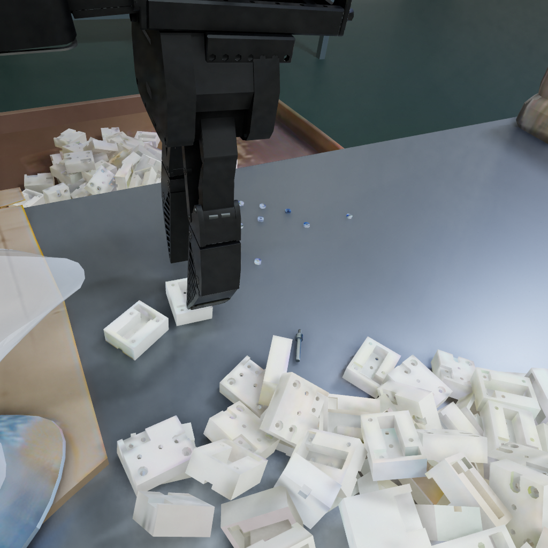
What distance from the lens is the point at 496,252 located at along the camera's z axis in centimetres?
46.4

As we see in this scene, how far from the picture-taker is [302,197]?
19.19 inches

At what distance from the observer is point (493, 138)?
651 millimetres

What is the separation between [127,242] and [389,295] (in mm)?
230

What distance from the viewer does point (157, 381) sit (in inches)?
12.28

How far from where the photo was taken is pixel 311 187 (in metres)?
0.50

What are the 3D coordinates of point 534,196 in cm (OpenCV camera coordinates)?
(30.8, -9.1, 55.3)

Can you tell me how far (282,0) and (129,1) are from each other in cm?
8.8

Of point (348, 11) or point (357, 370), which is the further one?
point (357, 370)

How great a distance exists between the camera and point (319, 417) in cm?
28.7

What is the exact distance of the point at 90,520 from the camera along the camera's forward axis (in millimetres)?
248

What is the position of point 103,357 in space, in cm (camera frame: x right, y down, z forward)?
(-11.6, 5.7, 31.9)

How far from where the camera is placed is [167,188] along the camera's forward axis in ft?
1.06

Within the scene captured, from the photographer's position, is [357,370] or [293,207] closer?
[357,370]

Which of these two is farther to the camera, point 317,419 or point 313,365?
point 313,365

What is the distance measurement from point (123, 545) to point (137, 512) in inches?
1.17

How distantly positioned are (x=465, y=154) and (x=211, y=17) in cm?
49.6
